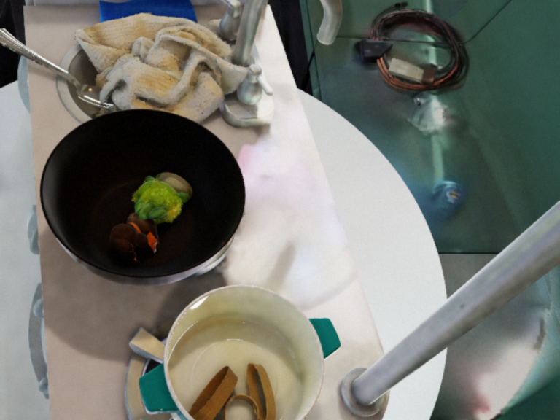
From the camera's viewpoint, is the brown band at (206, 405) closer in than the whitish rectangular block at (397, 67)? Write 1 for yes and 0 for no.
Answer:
1
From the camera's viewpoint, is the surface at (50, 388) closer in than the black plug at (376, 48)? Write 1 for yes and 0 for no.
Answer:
1
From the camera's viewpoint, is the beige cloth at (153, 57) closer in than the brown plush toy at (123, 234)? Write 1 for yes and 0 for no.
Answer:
0
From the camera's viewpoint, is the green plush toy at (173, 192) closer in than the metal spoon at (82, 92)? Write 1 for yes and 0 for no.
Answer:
1
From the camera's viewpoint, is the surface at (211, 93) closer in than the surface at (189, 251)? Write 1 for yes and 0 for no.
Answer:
0
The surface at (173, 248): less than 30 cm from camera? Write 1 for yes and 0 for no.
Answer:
0
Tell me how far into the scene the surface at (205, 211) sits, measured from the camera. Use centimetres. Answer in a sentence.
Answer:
From the viewpoint of this photo, the surface at (205, 211) is 60.2 cm away.
